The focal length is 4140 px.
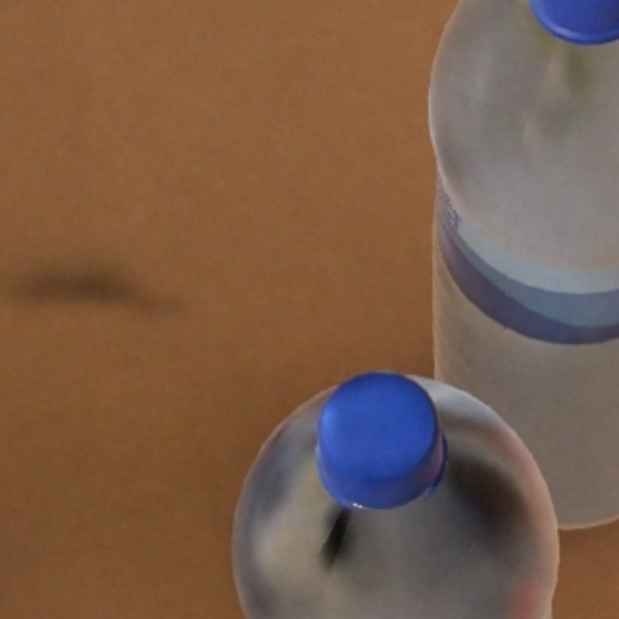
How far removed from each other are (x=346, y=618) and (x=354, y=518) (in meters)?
0.03

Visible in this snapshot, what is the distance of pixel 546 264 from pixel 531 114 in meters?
0.07

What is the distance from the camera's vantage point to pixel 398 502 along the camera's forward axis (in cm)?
102.0

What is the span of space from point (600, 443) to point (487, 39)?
0.21 m

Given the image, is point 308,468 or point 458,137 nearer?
point 308,468

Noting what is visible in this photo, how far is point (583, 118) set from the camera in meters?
1.08

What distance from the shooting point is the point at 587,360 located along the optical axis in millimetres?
1196

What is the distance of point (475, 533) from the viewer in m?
1.04

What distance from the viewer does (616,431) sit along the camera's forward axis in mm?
1254

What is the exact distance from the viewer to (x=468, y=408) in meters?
1.05

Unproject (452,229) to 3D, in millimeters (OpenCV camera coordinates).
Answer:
(41, -23, 1171)

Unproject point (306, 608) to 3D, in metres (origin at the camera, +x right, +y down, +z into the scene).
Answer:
(-0.001, 0.076, 1.047)

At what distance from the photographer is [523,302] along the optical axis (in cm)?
117.0

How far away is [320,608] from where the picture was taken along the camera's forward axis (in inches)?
41.08

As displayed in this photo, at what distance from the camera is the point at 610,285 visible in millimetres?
1153

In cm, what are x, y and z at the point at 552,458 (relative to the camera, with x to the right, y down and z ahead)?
(7.5, 4.6, 127.0)

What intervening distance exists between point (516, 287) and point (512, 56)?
0.10 m

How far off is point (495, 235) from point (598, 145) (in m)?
0.06

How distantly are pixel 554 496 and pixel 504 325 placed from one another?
0.401 ft
